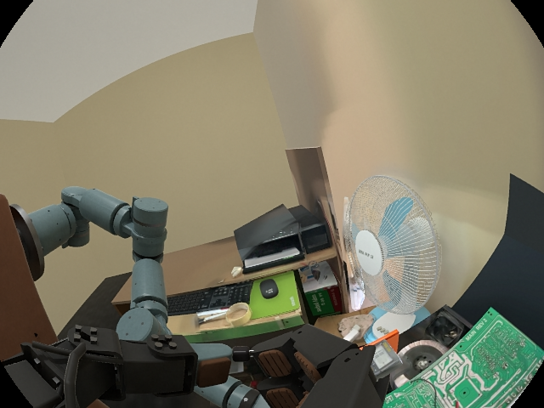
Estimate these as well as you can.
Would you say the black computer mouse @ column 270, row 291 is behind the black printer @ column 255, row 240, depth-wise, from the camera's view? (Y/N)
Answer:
N
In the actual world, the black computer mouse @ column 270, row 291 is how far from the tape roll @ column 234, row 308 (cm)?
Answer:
Around 13.1 centimeters
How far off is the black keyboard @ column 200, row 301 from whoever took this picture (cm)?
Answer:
Around 71.7 centimeters
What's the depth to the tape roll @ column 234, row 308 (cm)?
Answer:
Around 63.1 centimeters
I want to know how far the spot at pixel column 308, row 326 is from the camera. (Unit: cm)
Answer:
Around 10.1 centimeters
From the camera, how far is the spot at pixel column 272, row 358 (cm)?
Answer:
Around 9.2 centimeters
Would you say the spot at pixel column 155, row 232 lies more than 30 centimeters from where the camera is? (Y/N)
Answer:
Y
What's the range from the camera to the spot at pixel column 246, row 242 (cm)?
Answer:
Around 81.8 centimeters
